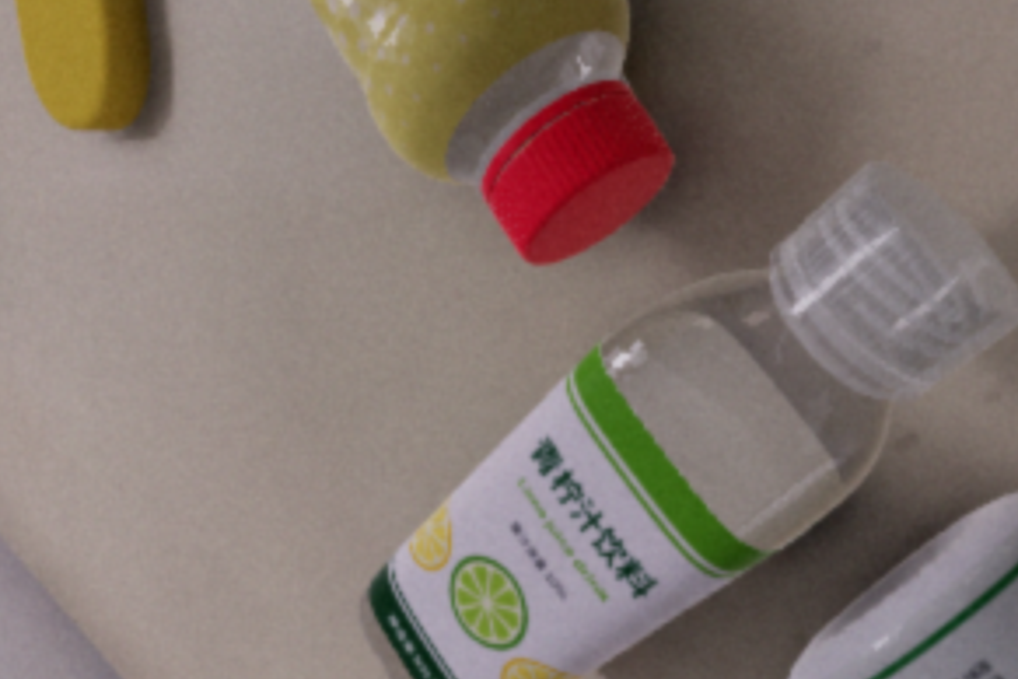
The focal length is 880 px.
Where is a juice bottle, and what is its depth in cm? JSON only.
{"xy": [624, 453], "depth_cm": 17.7}
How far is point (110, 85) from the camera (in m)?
0.343
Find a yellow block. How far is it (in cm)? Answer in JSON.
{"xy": [96, 26], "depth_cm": 33.4}
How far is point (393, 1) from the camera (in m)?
0.180
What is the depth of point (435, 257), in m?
0.276
